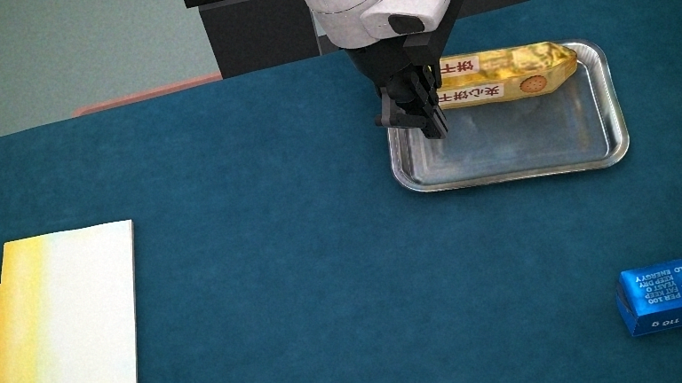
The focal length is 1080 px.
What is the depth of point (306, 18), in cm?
143.9
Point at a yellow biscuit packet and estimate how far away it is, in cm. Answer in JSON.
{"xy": [483, 84], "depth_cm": 120.1}
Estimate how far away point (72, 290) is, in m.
1.164
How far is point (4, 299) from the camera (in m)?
1.173
